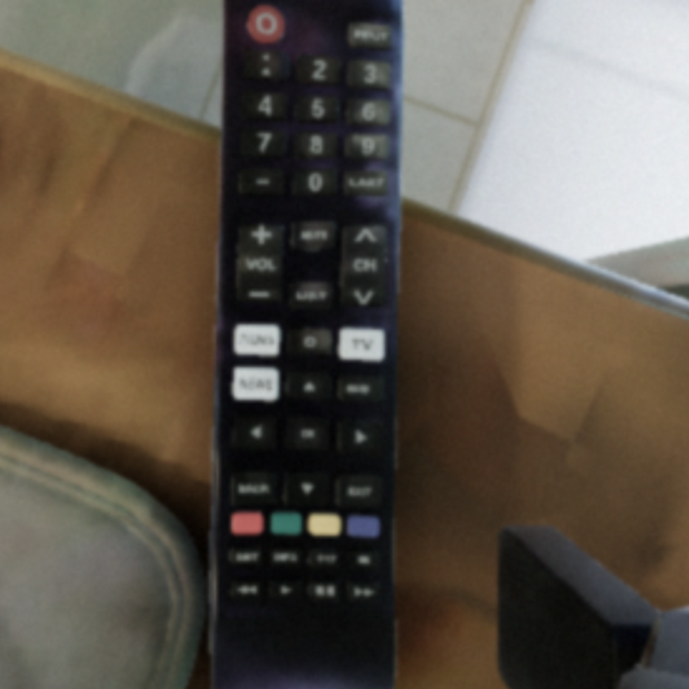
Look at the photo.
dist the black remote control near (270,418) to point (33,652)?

Straight-line distance, the black remote control near (270,418) to point (33,652): 82 mm.

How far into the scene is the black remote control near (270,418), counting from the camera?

The black remote control near (270,418) appears at a camera distance of 227 mm.

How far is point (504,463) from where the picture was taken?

Looking through the camera, point (504,463) is about 266 mm away.

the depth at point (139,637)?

The range from the camera to point (139,637) is 237 mm.

